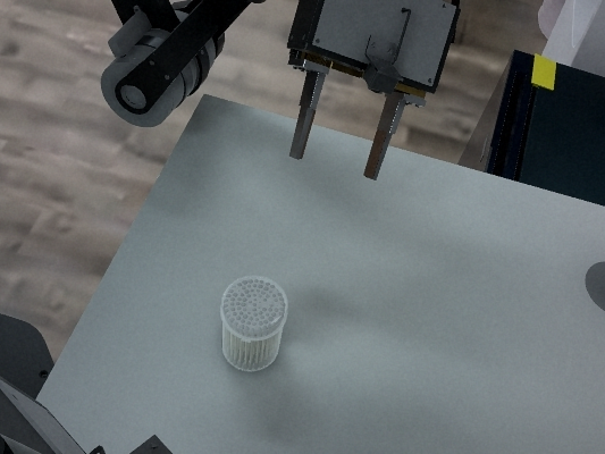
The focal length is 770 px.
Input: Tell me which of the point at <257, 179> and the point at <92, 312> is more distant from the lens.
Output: point at <257, 179>
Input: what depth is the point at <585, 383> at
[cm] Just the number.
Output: 72.3
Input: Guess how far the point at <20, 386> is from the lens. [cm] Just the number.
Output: 111.6
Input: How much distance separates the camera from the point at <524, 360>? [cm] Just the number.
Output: 73.1
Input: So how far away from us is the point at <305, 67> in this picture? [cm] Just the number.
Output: 67.5
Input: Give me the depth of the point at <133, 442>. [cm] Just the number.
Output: 64.6
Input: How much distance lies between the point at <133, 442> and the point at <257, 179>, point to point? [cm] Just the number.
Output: 31.2
